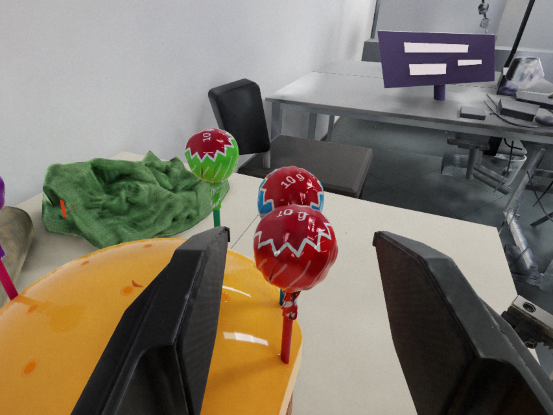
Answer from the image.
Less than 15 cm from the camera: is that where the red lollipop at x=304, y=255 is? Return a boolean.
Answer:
true
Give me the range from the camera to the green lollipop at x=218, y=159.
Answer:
Its depth is about 16.0 cm.
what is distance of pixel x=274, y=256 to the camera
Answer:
I'd estimate 9.7 cm.
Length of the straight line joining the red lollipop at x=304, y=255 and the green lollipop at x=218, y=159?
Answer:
Roughly 8.2 cm in a straight line.
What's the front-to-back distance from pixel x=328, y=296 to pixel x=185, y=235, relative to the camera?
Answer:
Pixel x=185, y=235 is farther by 10.1 cm.
